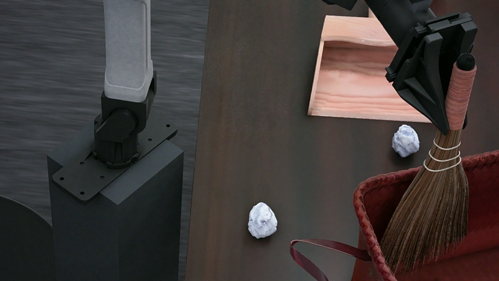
how far apart the broom at pixel (407, 236) and the white crumpled paper ball at pixel (409, 141)
In m, please. Return JSON.
Answer:
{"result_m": 0.27}
What width must the gripper clear to close on the white crumpled paper ball at pixel (409, 141) (m)? Return JSON.
Answer:
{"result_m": 0.04}
What distance separates the white crumpled paper ball at pixel (409, 141) from the camera (m)? Return JSON.
Answer:
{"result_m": 1.67}
